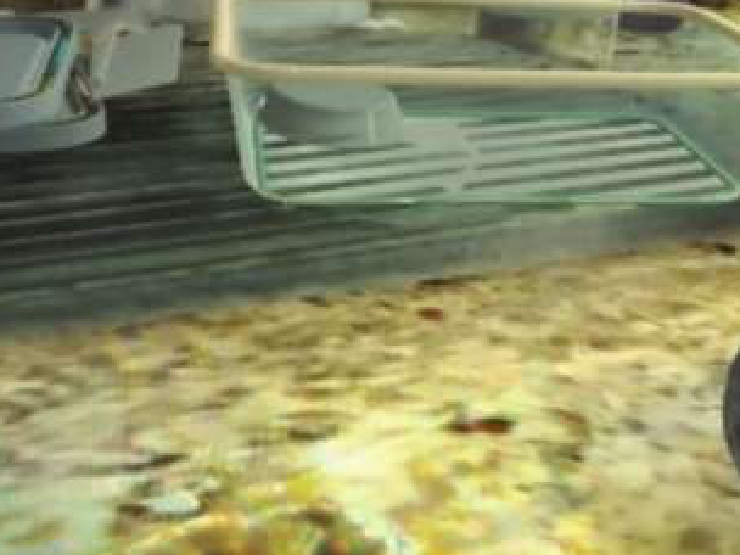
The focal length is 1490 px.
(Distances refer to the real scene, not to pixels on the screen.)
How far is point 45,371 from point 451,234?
14.0 centimetres

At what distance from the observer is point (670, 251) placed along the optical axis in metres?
0.51

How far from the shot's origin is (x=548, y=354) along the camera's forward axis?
1.381 feet

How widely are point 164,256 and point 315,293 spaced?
47 mm

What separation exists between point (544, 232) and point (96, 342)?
0.15m

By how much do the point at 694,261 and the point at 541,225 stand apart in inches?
2.28

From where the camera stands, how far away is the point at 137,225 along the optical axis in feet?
1.55

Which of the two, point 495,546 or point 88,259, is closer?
point 495,546

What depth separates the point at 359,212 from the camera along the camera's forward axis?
1.639 feet

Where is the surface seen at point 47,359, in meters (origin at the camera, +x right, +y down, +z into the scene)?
(-0.086, 0.022, 0.407)

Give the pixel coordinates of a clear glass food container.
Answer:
(531, 88)

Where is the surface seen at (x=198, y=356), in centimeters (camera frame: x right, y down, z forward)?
(-4.7, 2.2, 41.2)

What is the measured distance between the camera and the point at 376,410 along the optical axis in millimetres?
382

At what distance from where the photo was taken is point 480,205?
1.643 feet

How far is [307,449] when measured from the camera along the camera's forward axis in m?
0.36

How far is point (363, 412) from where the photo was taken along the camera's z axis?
0.38 meters
